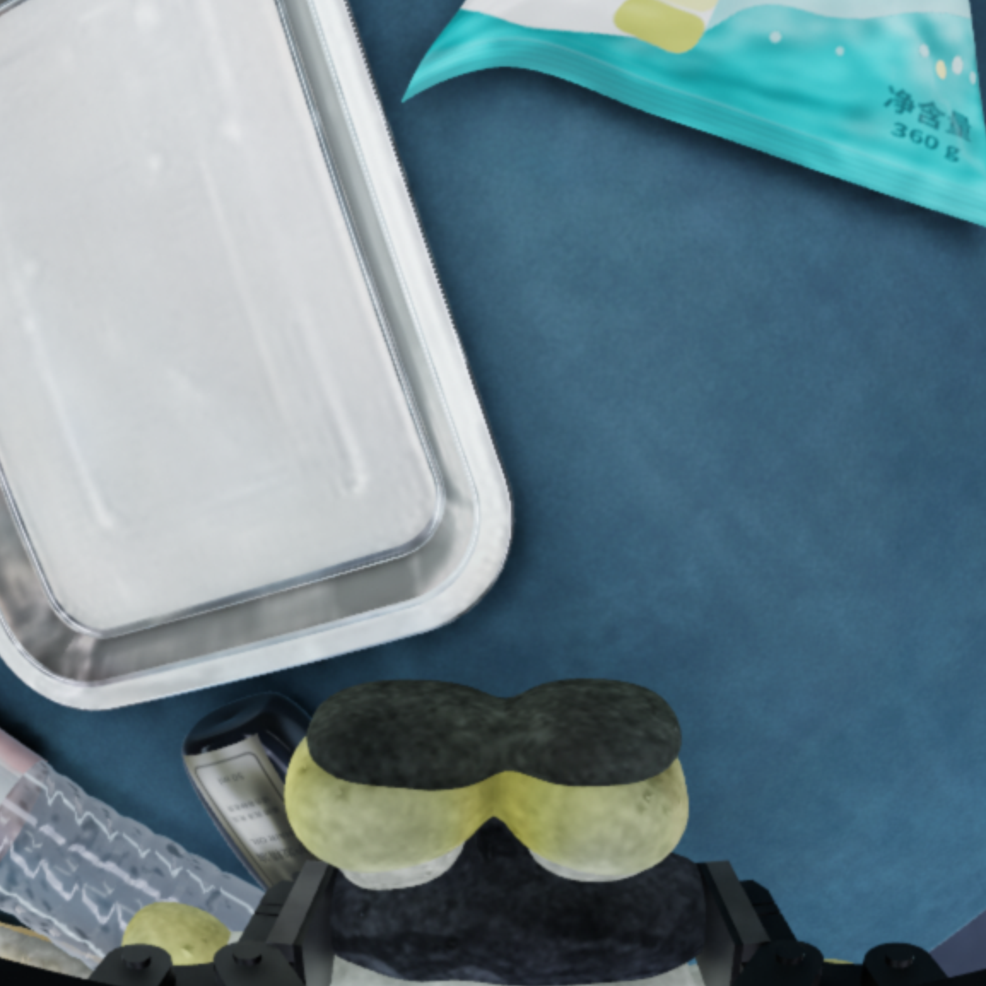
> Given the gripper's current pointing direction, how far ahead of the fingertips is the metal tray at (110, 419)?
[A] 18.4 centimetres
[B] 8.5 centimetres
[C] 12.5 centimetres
B
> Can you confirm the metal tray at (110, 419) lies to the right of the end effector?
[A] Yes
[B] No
B
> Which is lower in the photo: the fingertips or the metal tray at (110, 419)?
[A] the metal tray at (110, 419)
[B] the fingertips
B
